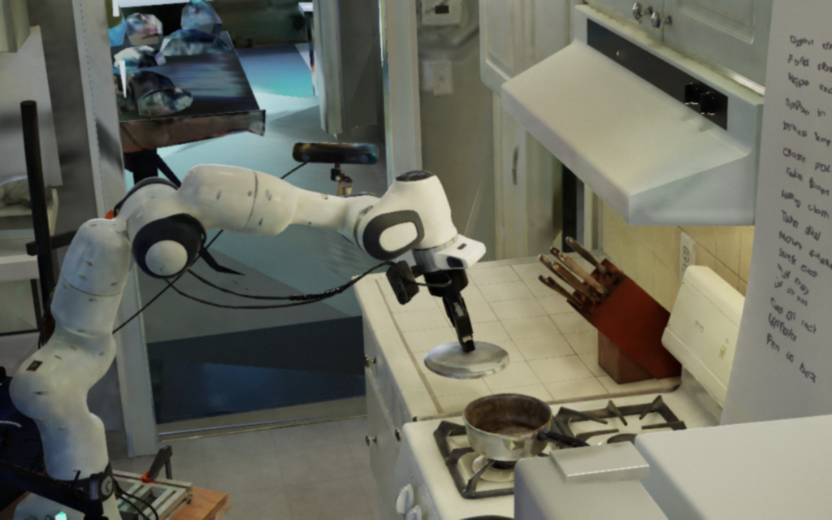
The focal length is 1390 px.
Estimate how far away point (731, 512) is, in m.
0.904
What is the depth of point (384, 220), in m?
2.425
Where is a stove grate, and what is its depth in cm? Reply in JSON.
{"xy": [643, 409], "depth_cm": 266.4}
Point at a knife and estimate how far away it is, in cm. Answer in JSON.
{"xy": [573, 263], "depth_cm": 263.3}
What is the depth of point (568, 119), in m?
2.124
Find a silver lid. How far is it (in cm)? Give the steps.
Location: (459, 361)
Edge pixels: (424, 362), (509, 358)
Span in pixels = √((509 - 424)² + (362 - 358)²) = 85 px
Actual span ≈ 15.8 cm
Depth = focal length × actual span / span in pixels = 1390 × 15.8 / 85 = 258.4 cm
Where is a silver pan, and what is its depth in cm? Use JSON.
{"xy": [496, 429], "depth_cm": 253.9}
